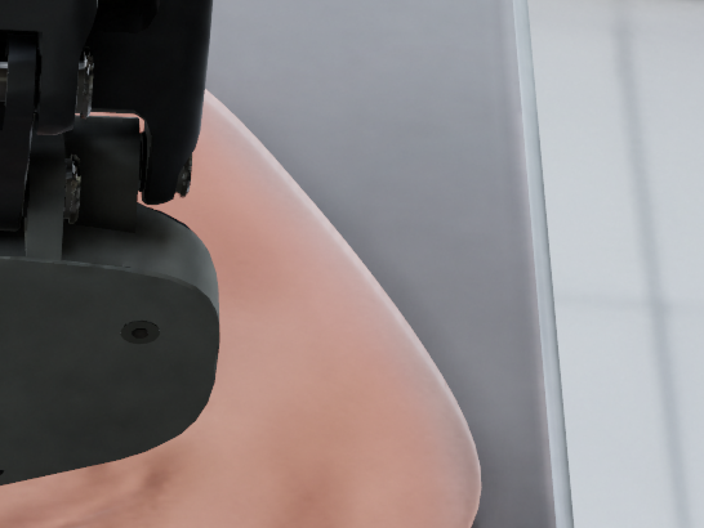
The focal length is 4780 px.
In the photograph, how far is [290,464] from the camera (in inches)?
25.47

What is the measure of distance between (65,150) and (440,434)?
0.432 feet

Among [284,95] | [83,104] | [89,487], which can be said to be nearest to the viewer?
[83,104]

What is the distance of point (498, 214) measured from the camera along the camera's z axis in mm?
725

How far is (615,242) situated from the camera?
247.6 cm

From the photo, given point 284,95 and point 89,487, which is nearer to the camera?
point 89,487

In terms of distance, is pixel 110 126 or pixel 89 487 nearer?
pixel 110 126

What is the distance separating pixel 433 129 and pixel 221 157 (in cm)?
4.1

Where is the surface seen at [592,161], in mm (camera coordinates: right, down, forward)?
(128, -55, 2548)

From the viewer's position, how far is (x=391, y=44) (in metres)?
0.770

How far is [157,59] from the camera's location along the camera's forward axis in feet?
1.766

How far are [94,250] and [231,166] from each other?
0.175 metres

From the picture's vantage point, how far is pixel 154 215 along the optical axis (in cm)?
55.8

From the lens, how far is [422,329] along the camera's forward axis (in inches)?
27.35

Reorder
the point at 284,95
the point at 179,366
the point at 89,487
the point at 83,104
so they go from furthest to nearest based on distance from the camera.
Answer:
the point at 284,95
the point at 89,487
the point at 179,366
the point at 83,104

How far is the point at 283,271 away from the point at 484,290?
3.2 centimetres

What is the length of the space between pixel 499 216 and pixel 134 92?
191mm

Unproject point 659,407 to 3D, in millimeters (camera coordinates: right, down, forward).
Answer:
(151, 70, 2341)

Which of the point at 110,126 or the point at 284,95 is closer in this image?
the point at 110,126

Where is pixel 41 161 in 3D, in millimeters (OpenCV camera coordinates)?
(-35, -12, 539)

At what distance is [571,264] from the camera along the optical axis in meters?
2.453

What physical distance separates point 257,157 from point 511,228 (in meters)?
0.040

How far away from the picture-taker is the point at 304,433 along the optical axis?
65.4cm
